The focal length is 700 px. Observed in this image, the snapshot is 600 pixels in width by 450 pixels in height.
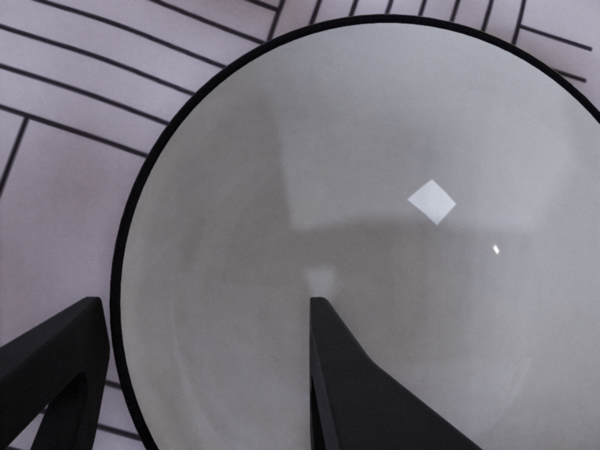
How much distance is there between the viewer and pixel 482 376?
0.589 ft

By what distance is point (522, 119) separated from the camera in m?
0.165

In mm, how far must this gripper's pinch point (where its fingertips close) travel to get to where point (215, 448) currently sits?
34

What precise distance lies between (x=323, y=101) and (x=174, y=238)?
4.9cm

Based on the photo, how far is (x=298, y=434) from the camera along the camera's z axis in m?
0.170

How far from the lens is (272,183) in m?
0.177

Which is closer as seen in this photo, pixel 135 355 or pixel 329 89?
pixel 135 355

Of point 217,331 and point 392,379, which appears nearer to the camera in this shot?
point 392,379

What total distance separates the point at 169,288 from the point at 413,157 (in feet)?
0.236

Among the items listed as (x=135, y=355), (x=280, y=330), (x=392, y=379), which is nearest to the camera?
(x=392, y=379)

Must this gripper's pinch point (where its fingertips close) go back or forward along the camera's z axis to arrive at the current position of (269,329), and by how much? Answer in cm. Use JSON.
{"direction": "forward", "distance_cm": 4.3}

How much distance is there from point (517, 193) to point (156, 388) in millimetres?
101

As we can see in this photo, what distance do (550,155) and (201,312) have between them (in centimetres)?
9.2

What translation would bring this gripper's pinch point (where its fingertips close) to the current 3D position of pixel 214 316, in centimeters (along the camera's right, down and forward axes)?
(-0.3, 0.3, 3.4)

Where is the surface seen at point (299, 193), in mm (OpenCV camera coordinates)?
(0, -8, 181)

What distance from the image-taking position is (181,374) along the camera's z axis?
0.510ft

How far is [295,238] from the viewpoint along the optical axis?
0.183m

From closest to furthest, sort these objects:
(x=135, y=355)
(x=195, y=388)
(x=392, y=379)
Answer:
(x=392, y=379) < (x=135, y=355) < (x=195, y=388)

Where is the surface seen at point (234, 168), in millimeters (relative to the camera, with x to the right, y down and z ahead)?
(-16, -14, 168)

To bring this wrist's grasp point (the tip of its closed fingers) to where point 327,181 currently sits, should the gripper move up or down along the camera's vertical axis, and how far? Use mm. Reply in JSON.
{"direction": "up", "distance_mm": 31}

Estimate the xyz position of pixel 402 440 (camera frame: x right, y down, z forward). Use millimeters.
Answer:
(11, 23, 75)

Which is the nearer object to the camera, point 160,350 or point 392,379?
point 392,379

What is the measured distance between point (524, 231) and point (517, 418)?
1.84 inches

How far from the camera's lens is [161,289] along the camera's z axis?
0.154m

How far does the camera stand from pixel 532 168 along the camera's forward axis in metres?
0.172

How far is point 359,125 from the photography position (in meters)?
0.177

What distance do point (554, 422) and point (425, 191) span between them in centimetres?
6.5
